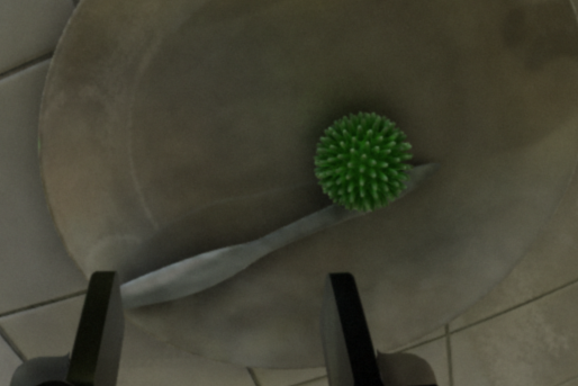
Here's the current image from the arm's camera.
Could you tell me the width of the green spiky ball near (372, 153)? Roughly 3.7 cm.
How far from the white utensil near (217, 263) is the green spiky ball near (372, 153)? It's about 7.6 cm.
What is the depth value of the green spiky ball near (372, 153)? 19.6 cm from the camera.
